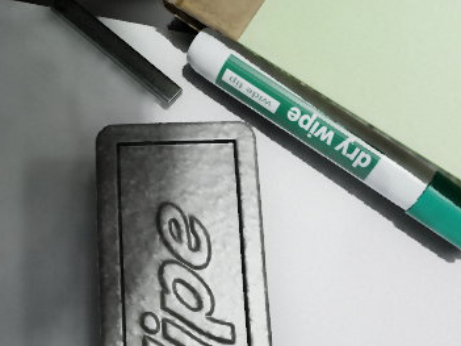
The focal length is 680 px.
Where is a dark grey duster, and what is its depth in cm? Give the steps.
Location: (176, 288)
Edge pixels: (101, 342), (271, 336)
Span in pixels = √((271 - 101)² + (342 - 336)²) = 170 px
Actual span ≈ 4.9 cm
Distance = focal length · actual span / span in pixels = 680 · 4.9 / 170 = 19.6 cm
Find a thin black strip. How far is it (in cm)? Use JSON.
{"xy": [141, 73], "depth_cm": 23.8}
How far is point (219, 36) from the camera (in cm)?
23.1
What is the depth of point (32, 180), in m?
0.232
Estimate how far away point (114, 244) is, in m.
0.199
